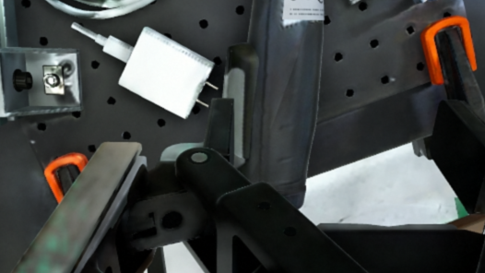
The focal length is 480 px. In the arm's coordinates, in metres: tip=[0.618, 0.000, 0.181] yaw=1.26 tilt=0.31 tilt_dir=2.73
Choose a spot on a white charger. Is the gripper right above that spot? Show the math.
White charger: at (178, 93)
Where the gripper would land: (293, 88)
Error right in the picture ~ -0.069 m
Error up in the picture ~ -0.007 m
Picture right, in the arm's axes = (cos(yaw), sin(yaw)) = (cos(1.26), sin(1.26)) = (0.306, 0.952)
Picture up, in the arm's axes = (-sin(yaw), cos(yaw)) = (-0.952, 0.306)
Move = error right * picture right + error up * picture up = -0.069 * (0.306, 0.952) + (-0.007) * (-0.952, 0.306) = (-0.014, -0.068) m
Target = tip + move = (0.618, 0.000) + (-0.014, -0.068) = (0.604, -0.068) m
Length of the move = sqrt((-0.014)**2 + (-0.068)**2) = 0.069 m
Lined up (within 0.02 m)? 0.069 >= 0.02, so no
